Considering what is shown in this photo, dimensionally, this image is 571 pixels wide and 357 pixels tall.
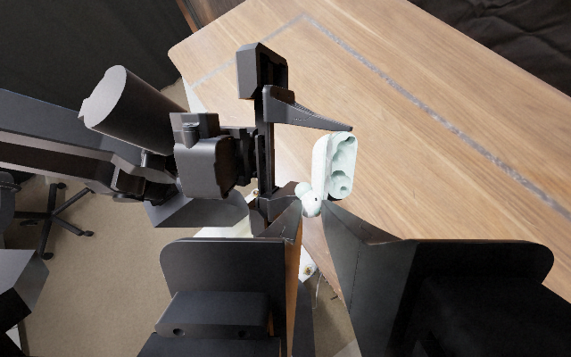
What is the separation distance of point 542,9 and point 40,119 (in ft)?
2.986

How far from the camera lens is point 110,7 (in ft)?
3.792

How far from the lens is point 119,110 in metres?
0.129

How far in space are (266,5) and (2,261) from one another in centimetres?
88.4

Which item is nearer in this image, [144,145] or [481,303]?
[481,303]

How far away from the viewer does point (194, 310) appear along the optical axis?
38mm

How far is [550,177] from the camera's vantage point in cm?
38.0

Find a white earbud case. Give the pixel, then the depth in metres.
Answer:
(328,153), 0.146 metres

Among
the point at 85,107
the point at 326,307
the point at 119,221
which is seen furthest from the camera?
the point at 119,221

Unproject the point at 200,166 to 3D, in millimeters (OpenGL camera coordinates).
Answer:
(-62, 9, -125)

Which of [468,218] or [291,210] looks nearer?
[291,210]

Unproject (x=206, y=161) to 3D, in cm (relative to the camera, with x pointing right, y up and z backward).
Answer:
(-5.7, 1.2, -12.4)

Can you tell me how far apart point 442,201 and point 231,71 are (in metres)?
0.691

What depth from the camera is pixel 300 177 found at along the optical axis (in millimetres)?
445

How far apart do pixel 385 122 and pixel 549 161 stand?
351mm

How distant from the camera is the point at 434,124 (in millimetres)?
441

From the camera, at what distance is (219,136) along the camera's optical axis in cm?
14.8

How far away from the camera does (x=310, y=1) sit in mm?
613
